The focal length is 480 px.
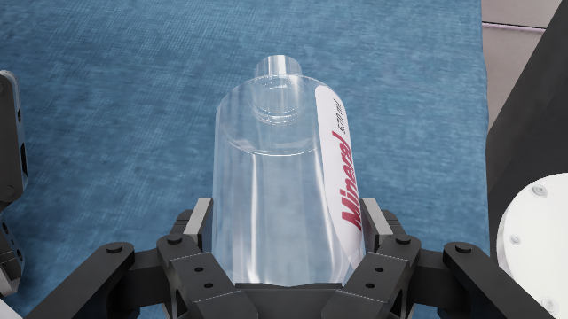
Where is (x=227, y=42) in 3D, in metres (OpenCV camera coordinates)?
(-0.043, -0.091, 0.374)

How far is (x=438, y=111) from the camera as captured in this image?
1.089 feet

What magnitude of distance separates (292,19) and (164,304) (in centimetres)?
28.2

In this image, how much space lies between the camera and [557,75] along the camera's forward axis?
1.877ft

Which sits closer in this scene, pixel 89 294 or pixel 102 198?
pixel 89 294

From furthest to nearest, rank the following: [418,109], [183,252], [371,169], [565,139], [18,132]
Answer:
1. [565,139]
2. [418,109]
3. [371,169]
4. [18,132]
5. [183,252]

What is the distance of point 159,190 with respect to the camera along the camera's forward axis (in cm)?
29.5

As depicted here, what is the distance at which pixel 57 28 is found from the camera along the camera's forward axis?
0.38m

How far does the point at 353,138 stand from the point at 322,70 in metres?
0.07

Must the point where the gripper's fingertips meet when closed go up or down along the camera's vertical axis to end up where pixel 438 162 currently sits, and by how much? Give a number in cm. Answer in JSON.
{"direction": "up", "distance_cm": 2.4}

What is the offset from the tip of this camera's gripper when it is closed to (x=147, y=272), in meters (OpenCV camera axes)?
(-0.045, 0.010, -0.050)

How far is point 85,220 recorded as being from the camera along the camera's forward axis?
0.28m

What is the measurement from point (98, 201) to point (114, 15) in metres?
0.17

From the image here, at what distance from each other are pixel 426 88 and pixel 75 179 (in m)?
0.24

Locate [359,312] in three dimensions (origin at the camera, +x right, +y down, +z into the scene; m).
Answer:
(0.017, 0.035, 0.111)

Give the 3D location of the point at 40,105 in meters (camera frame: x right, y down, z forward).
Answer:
(-0.169, -0.037, 0.335)

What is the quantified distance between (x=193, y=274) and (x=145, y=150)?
0.642 ft

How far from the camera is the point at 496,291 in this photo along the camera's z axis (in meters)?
0.13

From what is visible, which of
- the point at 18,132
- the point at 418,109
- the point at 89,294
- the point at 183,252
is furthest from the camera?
the point at 418,109

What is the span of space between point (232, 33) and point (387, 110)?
0.450 feet

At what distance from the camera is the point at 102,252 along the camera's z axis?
154 millimetres

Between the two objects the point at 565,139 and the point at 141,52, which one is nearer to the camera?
the point at 141,52

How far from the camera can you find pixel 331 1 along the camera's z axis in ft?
1.32

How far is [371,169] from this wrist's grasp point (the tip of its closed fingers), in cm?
11.4

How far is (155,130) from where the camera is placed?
0.32 metres

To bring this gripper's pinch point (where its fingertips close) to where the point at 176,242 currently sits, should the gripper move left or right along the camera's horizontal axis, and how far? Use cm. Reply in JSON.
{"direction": "left", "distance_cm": 3.7}

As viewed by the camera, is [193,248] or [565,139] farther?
[565,139]
